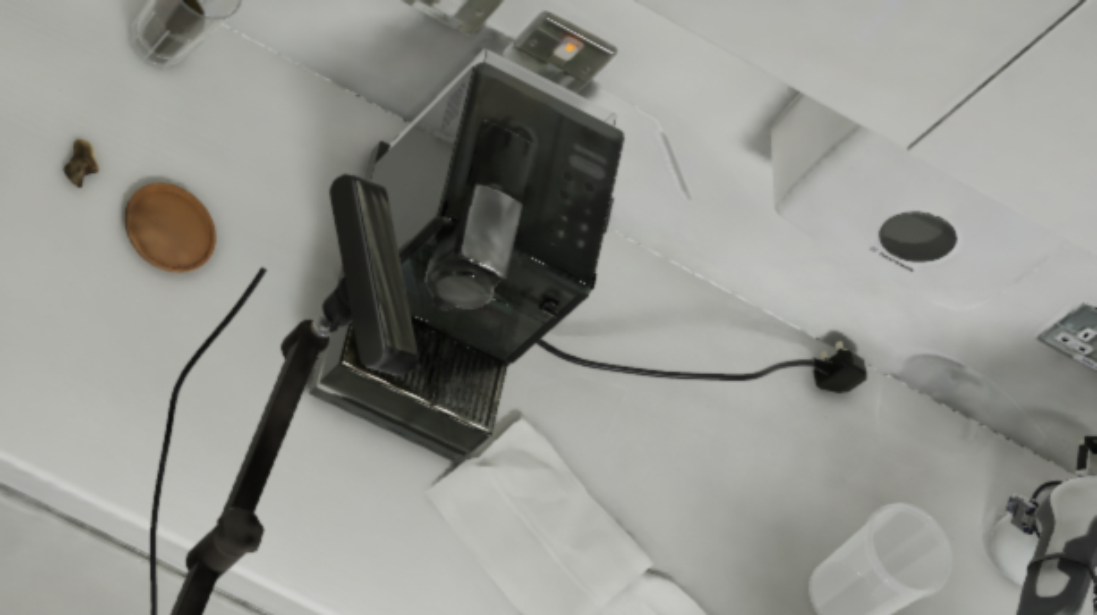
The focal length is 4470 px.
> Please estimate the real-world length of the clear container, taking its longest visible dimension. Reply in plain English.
0.15 metres or so.
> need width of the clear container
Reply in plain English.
I'd estimate 0.09 metres.
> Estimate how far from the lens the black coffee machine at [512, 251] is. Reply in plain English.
Estimated at 4.21 metres.
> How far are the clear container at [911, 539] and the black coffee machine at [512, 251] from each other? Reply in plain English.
Around 0.57 metres, point to point.
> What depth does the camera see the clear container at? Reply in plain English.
Roughly 4.50 metres.
